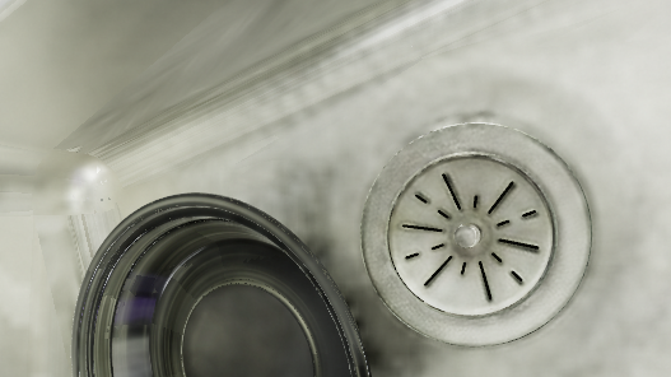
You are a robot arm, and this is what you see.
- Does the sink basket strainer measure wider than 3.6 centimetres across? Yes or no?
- Yes
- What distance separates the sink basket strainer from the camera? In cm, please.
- About 25.0 centimetres
